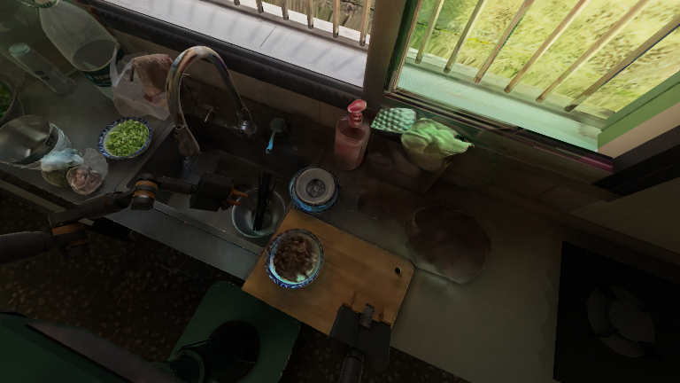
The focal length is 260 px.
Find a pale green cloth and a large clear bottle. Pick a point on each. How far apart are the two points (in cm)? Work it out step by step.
Pale green cloth: at (428, 156), depth ≈ 72.8 cm
Large clear bottle: at (94, 58), depth ≈ 90.1 cm
Gap in the image plane ≈ 115.4 cm
Depth gap = 90.1 − 72.8 = 17.3 cm
Straight-line distance = √(gap in the image plane² + depth gap²) = √(115.4² + 17.3²) = 116.7 cm
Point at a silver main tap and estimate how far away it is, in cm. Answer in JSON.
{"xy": [190, 148], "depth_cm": 72.9}
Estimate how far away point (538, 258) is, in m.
0.880
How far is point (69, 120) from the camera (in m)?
1.021
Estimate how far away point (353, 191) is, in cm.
94.9
